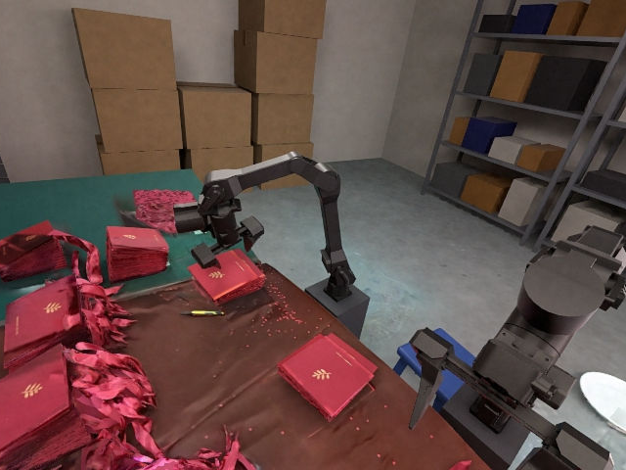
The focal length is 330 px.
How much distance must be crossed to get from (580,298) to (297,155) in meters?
0.562

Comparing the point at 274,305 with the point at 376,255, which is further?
the point at 376,255

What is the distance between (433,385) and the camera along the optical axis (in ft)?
1.188

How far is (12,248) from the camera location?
2.818ft

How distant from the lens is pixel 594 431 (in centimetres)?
126.6

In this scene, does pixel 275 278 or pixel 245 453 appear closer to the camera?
pixel 245 453

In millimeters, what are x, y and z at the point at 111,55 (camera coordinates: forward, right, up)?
(1908, -1197, 1062)

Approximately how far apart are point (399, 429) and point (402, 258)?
1.616 metres

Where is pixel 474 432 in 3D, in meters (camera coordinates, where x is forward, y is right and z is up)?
(0.659, 0.322, -0.393)

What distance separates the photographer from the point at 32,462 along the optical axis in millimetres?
501

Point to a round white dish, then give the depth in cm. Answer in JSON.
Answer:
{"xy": [602, 396], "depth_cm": 140.5}

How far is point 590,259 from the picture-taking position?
0.959 ft

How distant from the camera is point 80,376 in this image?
54.6cm

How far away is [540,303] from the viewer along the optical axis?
288 millimetres

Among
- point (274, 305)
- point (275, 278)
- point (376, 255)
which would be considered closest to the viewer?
point (274, 305)

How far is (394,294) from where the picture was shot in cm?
184.5

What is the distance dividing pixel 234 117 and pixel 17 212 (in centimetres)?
162.3

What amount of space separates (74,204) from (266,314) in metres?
0.931
